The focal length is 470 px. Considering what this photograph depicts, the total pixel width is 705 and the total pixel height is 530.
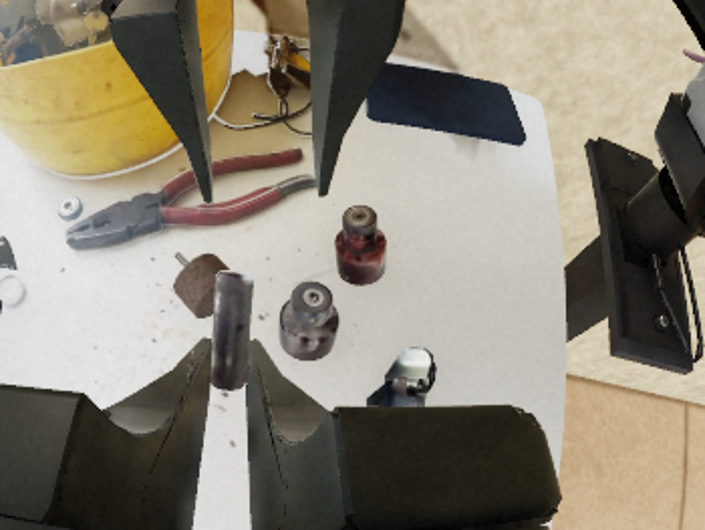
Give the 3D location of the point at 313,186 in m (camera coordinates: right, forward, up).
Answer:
(-0.029, 0.354, 0.060)

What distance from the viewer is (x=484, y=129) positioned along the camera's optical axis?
414 mm

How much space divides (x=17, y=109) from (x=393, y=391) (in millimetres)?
303

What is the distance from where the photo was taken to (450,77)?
1.455 ft

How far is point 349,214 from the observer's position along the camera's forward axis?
29.4cm

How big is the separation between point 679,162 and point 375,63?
26.9 cm

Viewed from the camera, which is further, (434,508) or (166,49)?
(166,49)

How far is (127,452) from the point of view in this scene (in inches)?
1.74

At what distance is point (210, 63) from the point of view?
31.6 centimetres

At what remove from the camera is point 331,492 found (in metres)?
0.033

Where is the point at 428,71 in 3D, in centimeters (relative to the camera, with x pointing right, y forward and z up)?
(8.1, 44.2, 19.2)

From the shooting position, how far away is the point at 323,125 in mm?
163

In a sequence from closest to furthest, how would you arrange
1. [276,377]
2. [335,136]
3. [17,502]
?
[17,502]
[276,377]
[335,136]

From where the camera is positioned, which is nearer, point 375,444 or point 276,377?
point 375,444

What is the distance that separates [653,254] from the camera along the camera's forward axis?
0.354 m

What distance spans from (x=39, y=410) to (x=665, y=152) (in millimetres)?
391
